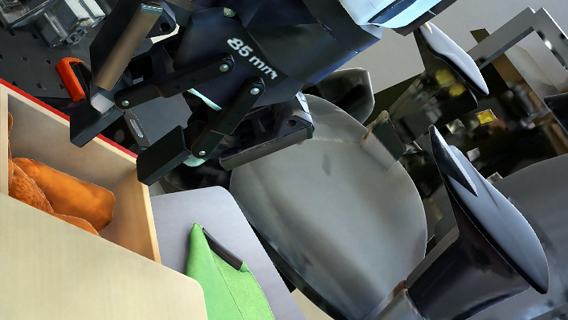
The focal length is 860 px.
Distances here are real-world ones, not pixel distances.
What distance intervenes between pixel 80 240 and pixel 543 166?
54.91 inches

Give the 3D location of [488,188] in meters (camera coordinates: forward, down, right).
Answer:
(1.208, 0.040, 0.288)

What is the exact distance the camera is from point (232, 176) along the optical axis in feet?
4.45

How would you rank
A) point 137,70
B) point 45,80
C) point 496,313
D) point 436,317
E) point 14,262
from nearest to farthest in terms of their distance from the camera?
point 14,262, point 137,70, point 45,80, point 436,317, point 496,313

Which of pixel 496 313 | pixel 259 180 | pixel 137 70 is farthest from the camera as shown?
pixel 496 313

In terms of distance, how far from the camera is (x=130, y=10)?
41.9 cm

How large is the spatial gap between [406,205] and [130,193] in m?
1.20

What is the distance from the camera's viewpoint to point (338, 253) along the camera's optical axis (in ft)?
4.58

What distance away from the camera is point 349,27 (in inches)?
16.37

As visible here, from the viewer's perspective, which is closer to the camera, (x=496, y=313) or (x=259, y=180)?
(x=259, y=180)

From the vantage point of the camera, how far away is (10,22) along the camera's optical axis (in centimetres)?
67.2

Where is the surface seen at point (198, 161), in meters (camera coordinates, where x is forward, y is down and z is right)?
(0.509, 0.001, -0.051)

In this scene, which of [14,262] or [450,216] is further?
[450,216]

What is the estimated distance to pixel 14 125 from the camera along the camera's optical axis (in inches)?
20.72

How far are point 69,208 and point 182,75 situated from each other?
0.474 feet

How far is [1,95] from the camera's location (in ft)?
1.65

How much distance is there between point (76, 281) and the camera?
0.43 metres

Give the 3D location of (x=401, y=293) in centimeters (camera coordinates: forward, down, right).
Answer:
(124.5, 19.3, 17.0)

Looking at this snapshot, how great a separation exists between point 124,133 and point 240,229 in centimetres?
19.3

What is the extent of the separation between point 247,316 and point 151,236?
227mm

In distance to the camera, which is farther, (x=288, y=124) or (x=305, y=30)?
(x=288, y=124)

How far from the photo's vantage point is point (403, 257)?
1545mm

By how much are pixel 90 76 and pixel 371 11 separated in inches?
15.19
